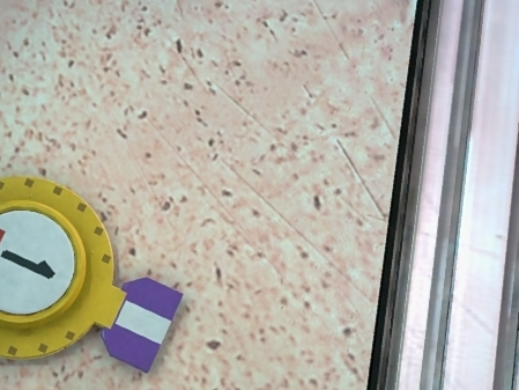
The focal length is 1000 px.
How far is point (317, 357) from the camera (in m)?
0.40
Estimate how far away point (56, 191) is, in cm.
39.3
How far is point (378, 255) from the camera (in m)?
0.41
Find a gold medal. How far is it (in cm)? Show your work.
Pixel: (121, 317)
Edge pixels: (15, 359), (85, 202)
Size in the image = sqrt((85 - 15)^2 + (359 - 202)^2) = 172 px
True size: about 6.7 cm
Distance = focal length * true size / size in the image = 1000 * 6.7 / 172 = 39.0 cm
